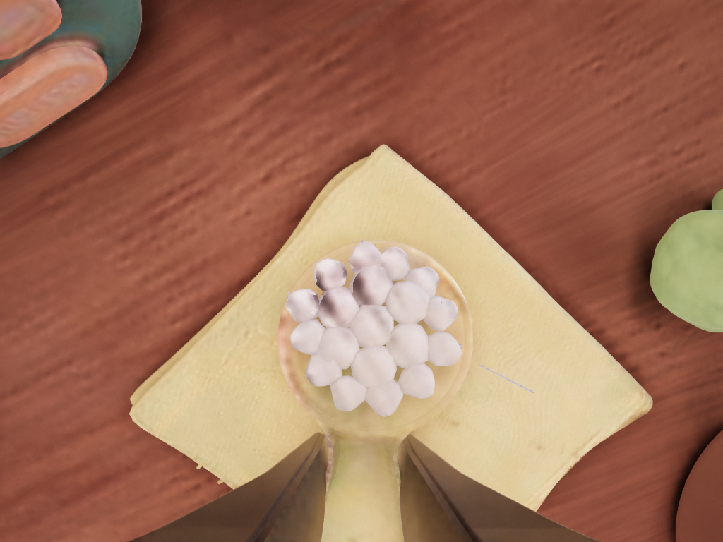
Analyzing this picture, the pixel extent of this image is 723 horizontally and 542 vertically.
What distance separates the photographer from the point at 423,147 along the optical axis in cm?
12.9

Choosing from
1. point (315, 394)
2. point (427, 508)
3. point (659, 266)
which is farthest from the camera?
point (659, 266)

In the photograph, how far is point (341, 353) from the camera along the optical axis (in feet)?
0.267

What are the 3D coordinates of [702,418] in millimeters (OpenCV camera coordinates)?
(103, 45, 139)

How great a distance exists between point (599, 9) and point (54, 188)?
0.158 m

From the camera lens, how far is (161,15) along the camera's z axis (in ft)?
0.405

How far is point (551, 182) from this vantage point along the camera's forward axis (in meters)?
0.130

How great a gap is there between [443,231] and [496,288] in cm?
2.1

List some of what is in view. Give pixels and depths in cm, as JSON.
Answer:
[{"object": "yellow brush", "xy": [341, 320], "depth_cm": 8.3}]

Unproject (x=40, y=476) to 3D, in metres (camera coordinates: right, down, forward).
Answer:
(-0.097, 0.062, 0.138)

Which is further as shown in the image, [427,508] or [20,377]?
[20,377]

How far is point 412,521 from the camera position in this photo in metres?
0.086

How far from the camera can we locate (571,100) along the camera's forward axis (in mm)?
128

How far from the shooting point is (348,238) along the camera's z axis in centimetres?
12.1

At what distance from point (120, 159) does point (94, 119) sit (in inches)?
0.49

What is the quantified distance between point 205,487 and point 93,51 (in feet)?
0.399

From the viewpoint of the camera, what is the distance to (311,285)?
0.100 meters

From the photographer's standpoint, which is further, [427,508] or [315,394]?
[315,394]
